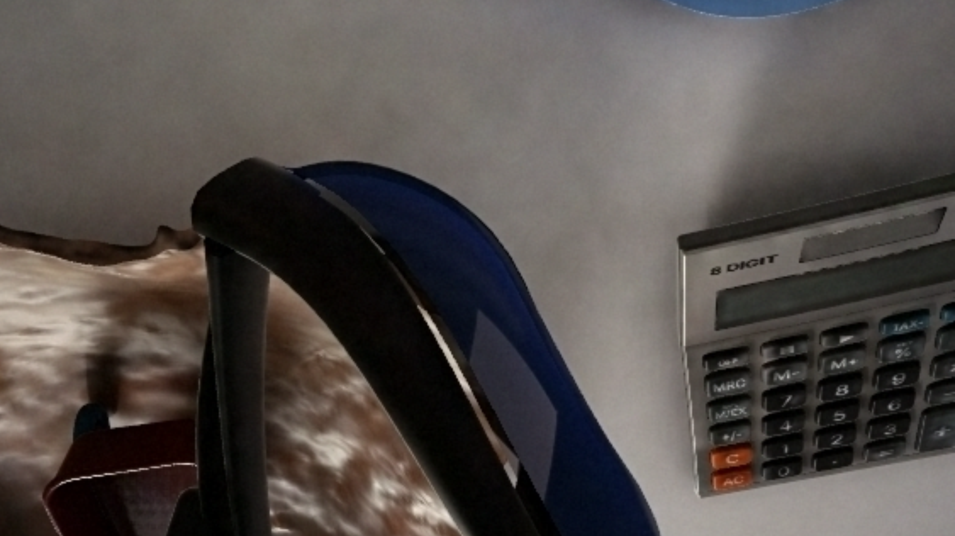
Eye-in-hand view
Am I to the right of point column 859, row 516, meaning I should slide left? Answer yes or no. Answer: no
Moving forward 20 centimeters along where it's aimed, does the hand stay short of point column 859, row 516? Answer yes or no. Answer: no
